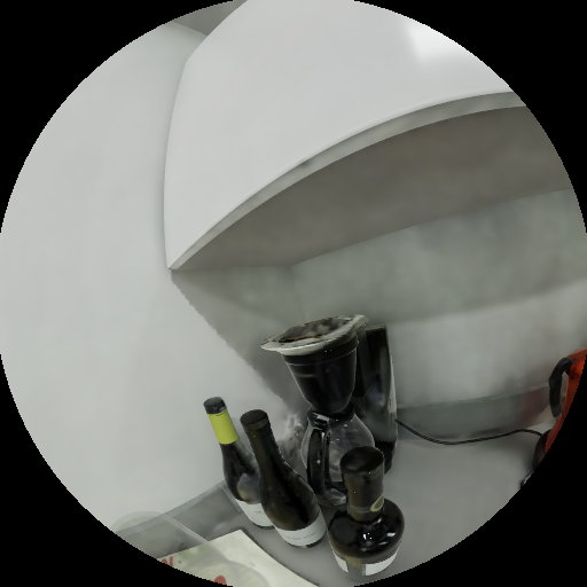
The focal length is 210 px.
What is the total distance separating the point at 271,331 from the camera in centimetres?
44.9

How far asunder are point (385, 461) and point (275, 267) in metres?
0.514

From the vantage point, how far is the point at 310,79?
0.100 metres

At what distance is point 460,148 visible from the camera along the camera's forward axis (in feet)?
0.323

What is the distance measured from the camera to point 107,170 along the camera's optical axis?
203 mm

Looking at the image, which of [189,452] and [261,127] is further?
[189,452]

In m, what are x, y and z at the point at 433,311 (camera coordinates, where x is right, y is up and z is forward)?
(0.280, -0.035, 0.345)

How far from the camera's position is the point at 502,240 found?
0.775 ft

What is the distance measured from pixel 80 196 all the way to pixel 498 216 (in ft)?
2.374

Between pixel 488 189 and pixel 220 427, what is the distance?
50.4 cm

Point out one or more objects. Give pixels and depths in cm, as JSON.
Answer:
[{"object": "wine bottle", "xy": [292, 513], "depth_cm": 15.2}]

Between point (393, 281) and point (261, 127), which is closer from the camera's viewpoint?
point (261, 127)

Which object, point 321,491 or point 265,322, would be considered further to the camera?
point 265,322

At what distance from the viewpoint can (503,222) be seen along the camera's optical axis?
0.228 m

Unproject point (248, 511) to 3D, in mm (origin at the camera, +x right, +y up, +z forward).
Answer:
(-76, -365, 199)

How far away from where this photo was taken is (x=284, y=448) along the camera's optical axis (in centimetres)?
37.4

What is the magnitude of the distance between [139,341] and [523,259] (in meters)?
0.674

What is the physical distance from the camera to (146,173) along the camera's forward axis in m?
0.266
